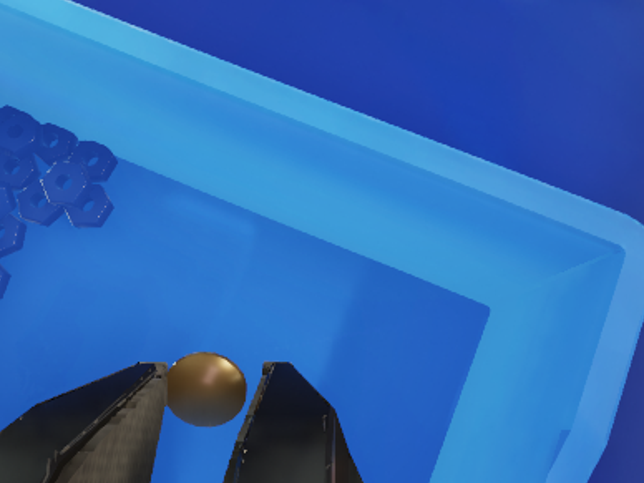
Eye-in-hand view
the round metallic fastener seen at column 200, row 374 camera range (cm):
7.9
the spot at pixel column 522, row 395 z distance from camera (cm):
8.6
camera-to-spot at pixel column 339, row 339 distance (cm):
11.6
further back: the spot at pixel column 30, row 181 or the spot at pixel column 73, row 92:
spot at pixel column 30, row 181
